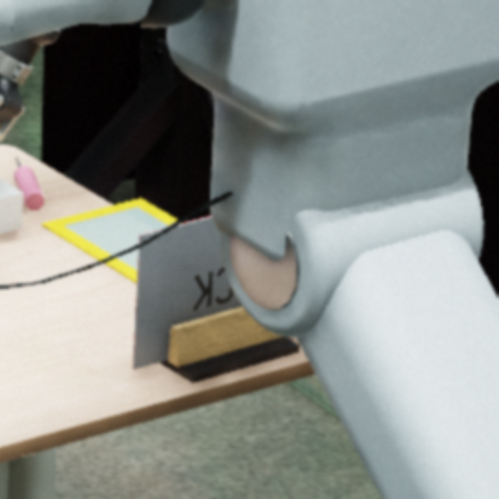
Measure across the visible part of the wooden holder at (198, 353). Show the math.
Real size ≈ 5.7 cm
Opposite edges: (217, 314), (234, 370)
Size in the image = √((234 - 217)² + (370 - 314)²) = 59 px
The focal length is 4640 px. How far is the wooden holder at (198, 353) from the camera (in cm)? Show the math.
Depth = focal length · real size / size in the image = 4640 · 5.7 / 59 = 448.3 cm
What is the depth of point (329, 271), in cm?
407.2
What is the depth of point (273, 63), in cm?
396.7
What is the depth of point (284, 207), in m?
4.077
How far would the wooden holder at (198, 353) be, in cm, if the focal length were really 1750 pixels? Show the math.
Depth = focal length · real size / size in the image = 1750 · 5.7 / 59 = 169.1 cm
